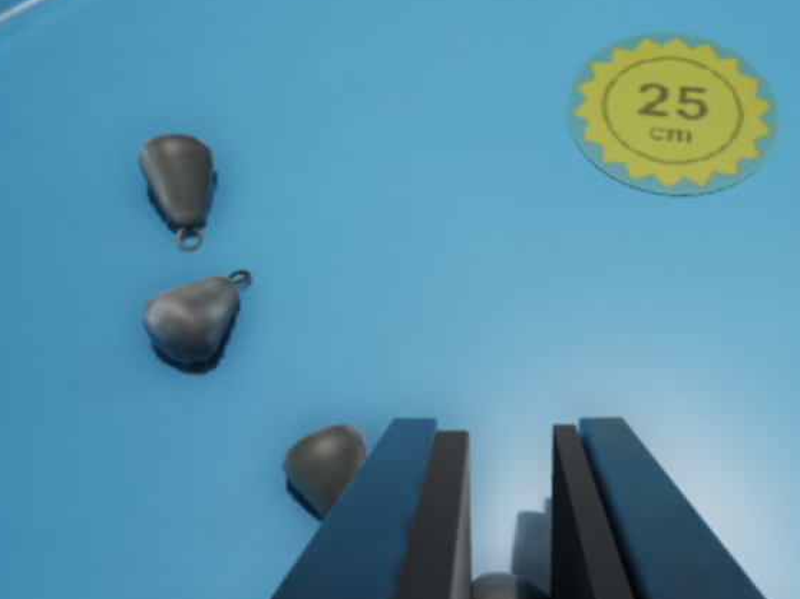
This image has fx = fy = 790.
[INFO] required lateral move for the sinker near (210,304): left
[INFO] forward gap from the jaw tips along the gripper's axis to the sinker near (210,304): 0.8 inches
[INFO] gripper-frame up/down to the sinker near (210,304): 0.8 inches up
